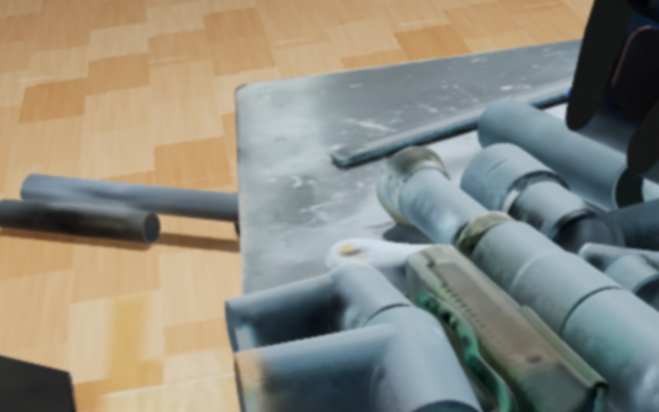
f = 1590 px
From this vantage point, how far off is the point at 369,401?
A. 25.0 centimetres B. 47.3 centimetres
B
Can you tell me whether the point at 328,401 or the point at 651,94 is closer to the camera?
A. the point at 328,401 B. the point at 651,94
A
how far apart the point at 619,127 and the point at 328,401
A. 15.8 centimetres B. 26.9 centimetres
A
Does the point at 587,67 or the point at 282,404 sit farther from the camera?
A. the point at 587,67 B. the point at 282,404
A
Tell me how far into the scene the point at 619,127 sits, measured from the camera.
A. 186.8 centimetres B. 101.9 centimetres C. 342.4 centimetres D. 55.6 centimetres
D
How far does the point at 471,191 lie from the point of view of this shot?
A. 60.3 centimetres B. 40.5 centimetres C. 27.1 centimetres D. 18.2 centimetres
A
